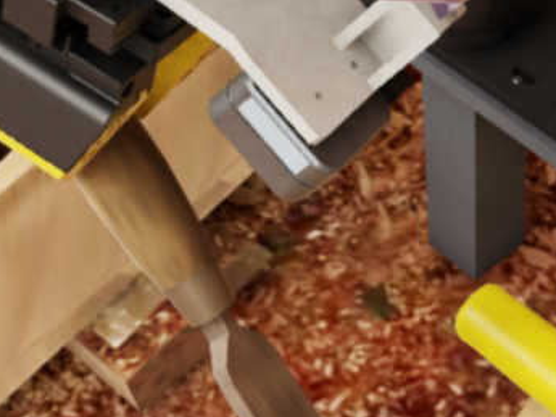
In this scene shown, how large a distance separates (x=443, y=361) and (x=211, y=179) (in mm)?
181

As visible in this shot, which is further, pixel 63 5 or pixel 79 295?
pixel 79 295

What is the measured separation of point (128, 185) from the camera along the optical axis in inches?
21.20

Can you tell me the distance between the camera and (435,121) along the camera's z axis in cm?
91.4

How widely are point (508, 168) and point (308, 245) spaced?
15.3 centimetres

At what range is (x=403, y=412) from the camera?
939mm

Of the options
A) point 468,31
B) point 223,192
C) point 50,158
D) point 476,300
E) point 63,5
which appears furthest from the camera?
point 223,192

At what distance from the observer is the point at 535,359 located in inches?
25.29

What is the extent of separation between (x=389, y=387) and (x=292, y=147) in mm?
512

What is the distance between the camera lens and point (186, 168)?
3.112 ft

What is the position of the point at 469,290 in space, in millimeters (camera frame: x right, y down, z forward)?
(120, 51, 990)

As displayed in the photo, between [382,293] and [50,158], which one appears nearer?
[50,158]

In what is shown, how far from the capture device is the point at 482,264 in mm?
987

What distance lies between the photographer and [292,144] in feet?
1.502

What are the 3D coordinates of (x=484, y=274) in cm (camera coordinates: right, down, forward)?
(13.0, 4.2, 99.7)

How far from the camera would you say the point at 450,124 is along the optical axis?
35.55 inches

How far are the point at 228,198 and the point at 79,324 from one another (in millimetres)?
159
